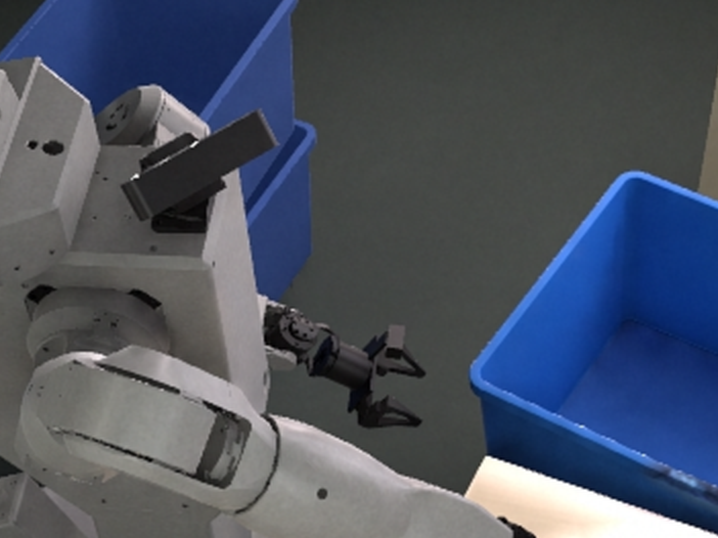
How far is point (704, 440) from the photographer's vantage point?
107.00 inches

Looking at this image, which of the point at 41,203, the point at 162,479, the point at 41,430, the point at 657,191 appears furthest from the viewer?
the point at 657,191

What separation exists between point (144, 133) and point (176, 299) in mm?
280

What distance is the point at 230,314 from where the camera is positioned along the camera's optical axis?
198.7cm

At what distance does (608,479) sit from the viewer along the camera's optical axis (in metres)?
2.418

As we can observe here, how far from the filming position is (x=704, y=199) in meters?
2.639

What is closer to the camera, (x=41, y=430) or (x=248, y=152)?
(x=41, y=430)

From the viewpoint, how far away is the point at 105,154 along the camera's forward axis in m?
1.983

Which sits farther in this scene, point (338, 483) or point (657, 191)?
point (657, 191)

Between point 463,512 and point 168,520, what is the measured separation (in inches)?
28.07

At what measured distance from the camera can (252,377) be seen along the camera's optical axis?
2151 mm

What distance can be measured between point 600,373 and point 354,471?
133.6 cm

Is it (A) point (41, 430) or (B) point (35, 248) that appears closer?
(A) point (41, 430)

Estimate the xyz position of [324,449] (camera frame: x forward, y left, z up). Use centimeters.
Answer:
(153.4, 3.1, -15.8)

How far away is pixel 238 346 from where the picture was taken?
2.046 meters

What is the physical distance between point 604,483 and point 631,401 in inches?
14.60

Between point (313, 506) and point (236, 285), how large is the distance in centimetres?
54.3

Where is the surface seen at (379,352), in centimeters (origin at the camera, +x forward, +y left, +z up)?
(251.0, -2.9, -12.1)

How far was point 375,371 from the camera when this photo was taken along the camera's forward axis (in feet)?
8.144

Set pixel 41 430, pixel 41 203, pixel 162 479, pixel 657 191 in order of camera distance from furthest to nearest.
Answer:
pixel 657 191
pixel 41 203
pixel 41 430
pixel 162 479

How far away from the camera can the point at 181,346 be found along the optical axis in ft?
6.454

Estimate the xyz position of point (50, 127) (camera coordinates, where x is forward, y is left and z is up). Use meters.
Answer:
(1.904, 0.335, 0.153)

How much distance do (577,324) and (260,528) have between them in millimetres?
1275
